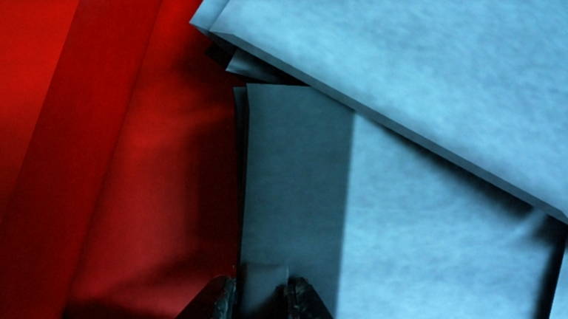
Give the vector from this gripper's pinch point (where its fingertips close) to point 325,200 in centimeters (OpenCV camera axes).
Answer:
(1.4, -2.4, 0.1)

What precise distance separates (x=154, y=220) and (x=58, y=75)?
6.6 cm

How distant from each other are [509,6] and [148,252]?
0.415ft

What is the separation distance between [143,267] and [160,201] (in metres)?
0.022

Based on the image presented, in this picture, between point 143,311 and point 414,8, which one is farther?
point 143,311

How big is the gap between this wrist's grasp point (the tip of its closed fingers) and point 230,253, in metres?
0.049

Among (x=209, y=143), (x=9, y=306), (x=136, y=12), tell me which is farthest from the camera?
(x=209, y=143)

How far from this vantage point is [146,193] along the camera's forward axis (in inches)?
5.58

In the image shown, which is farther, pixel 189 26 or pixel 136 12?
pixel 189 26

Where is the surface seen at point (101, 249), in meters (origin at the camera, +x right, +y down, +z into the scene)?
(-0.060, 0.030, 0.138)

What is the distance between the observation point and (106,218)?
0.139m

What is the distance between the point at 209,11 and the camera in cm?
10.1

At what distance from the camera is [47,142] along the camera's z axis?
0.298 ft

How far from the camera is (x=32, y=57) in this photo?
8.5cm

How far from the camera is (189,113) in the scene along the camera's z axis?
14.7 cm

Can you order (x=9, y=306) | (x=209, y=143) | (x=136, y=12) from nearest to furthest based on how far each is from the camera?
(x=9, y=306)
(x=136, y=12)
(x=209, y=143)

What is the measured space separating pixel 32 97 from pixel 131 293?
0.078 meters

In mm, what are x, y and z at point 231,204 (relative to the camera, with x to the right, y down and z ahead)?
(-18, 16, 146)

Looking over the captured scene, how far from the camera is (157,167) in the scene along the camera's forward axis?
5.64 inches

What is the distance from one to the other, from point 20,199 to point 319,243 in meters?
0.065

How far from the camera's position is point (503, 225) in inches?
3.94

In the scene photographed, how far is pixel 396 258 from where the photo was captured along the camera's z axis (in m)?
0.102

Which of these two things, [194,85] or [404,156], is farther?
[194,85]

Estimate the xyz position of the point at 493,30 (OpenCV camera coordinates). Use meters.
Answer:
(0.049, -0.030, 0.096)

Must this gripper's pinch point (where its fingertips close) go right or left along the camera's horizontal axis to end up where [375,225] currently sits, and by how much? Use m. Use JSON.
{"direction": "right", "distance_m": 0.027}

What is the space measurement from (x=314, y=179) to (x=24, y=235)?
66 mm
